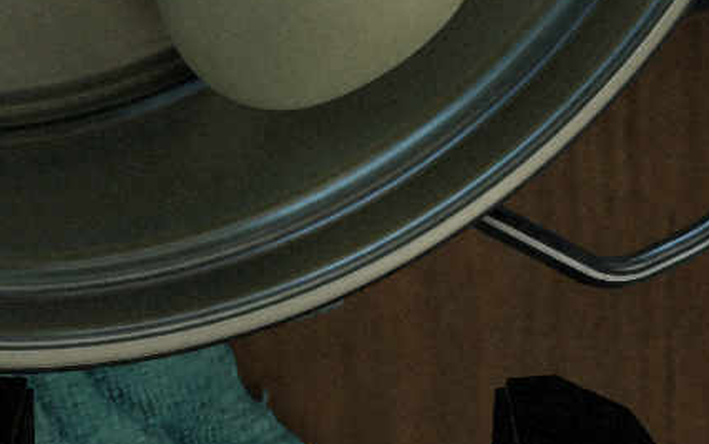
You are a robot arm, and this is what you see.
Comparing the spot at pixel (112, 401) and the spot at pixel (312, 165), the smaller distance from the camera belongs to the spot at pixel (312, 165).
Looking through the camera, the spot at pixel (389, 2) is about 11.1 centimetres away.
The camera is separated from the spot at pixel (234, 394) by 22.3 centimetres.
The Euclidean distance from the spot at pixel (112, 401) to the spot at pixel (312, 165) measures 9.3 centimetres.
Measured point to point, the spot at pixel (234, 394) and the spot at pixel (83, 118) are 8.6 centimetres apart.
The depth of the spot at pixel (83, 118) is 14.2 centimetres.
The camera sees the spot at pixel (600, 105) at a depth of 12.6 centimetres.
